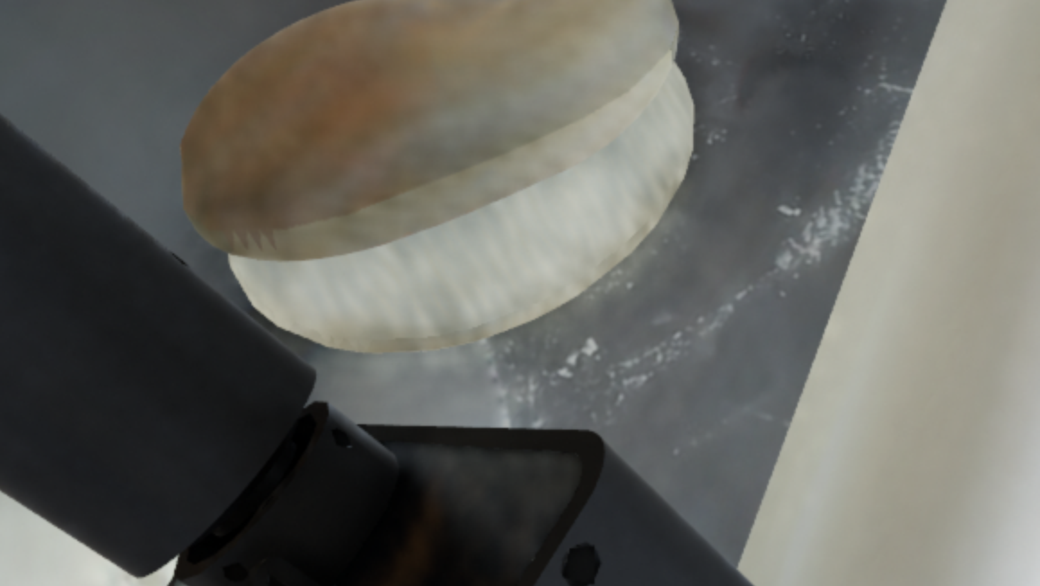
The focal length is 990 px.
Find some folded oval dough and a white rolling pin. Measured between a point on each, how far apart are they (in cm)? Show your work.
Folded oval dough: pixel (480, 96), depth ~ 27.3 cm
White rolling pin: pixel (994, 308), depth ~ 23.9 cm
Gap across the image ~ 14.3 cm
Depth gap = 27.3 - 23.9 = 3.4 cm
Distance = sqrt(gap across the image**2 + depth gap**2) = sqrt(14.3**2 + 3.4**2) = 14.7 cm
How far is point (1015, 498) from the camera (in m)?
0.219
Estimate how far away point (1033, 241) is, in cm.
24.4
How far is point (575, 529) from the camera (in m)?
0.116
